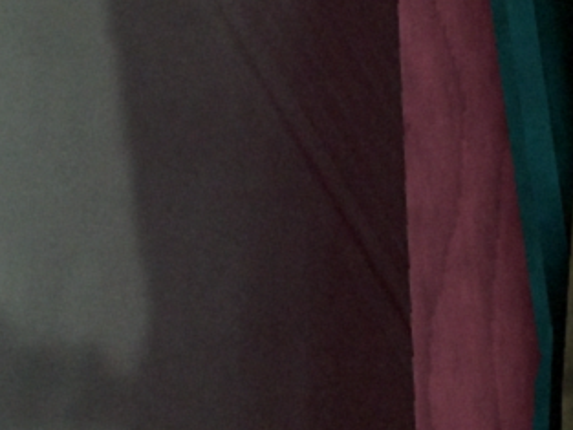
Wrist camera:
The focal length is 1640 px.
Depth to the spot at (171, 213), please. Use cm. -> 22.9 cm
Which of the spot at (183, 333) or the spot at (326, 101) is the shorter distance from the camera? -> the spot at (183, 333)
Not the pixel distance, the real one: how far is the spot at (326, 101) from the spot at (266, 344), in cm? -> 4.5 cm
